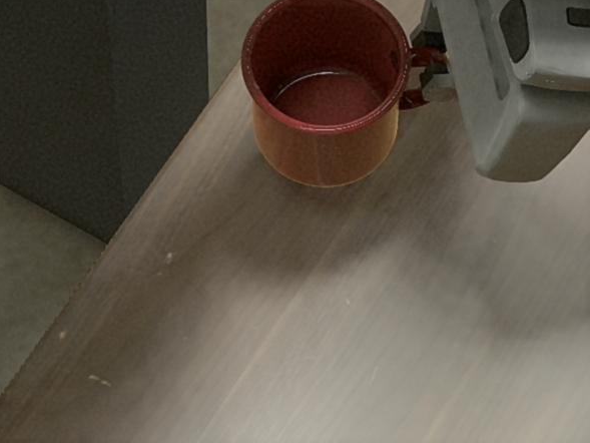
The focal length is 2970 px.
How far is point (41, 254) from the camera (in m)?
2.676
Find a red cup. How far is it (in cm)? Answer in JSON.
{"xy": [304, 112], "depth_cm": 169.6}
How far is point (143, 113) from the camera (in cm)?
249.4
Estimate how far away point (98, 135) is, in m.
2.482
